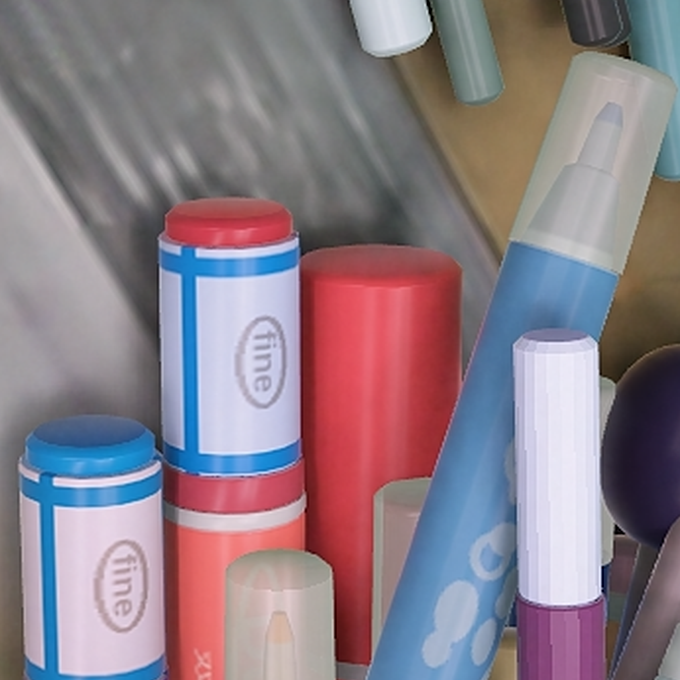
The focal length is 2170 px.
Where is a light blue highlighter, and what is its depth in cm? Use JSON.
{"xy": [584, 181], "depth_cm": 22.9}
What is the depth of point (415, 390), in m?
0.248
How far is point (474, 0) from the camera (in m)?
0.258
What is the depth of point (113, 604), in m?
0.236
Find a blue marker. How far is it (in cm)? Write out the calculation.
Location: (99, 511)
Edge pixels: (23, 623), (164, 621)
Size in the image = √((164 - 23)² + (623 - 621)²) = 141 px
True size ≈ 1.6 cm
Depth = focal length × true size / size in the image = 2170 × 1.6 / 141 = 24.6 cm
